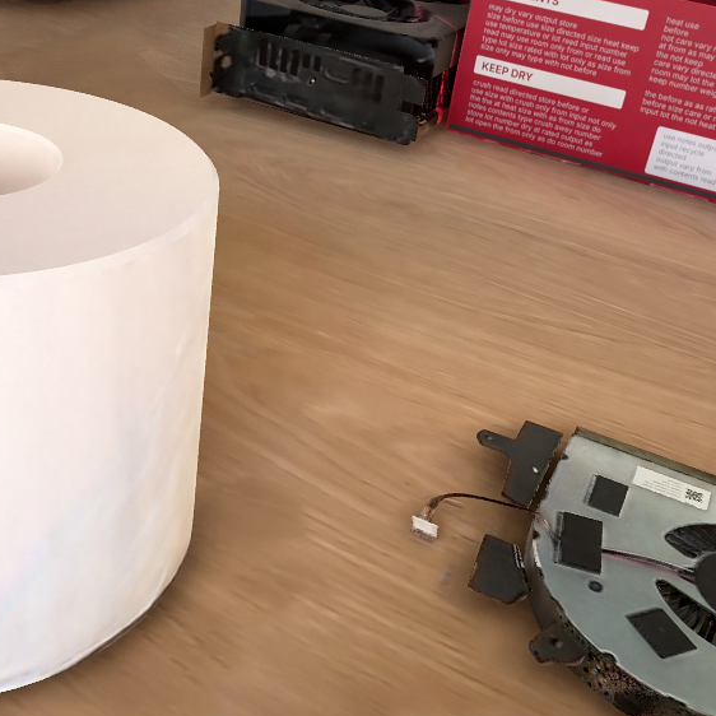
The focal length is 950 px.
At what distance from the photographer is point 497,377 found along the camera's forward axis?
13.07 inches

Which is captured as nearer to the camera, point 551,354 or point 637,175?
point 551,354

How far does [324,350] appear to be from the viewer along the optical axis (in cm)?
33.0

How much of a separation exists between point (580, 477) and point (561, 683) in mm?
66

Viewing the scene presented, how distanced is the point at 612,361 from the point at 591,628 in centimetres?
15.1

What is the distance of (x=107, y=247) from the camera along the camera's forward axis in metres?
0.16

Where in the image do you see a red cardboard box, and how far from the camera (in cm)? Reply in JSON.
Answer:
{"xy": [561, 29], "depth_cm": 51.2}

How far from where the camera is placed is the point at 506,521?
10.52 inches

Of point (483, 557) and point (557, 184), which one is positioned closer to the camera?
point (483, 557)

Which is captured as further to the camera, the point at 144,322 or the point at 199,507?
the point at 199,507

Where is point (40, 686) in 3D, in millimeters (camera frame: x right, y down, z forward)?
(-66, 68, 200)

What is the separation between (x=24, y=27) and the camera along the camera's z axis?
2.058 feet

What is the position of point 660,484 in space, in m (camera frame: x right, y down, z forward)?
(0.086, 0.036, 0.273)

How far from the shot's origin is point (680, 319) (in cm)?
39.3

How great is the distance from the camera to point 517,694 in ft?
0.71

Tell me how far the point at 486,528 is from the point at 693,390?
0.12 meters

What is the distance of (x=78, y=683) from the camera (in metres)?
0.20

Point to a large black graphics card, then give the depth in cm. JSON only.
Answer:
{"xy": [288, 36], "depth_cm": 52.7}

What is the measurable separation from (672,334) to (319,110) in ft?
0.81

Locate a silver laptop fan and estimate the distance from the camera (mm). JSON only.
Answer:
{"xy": [672, 594], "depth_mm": 240}
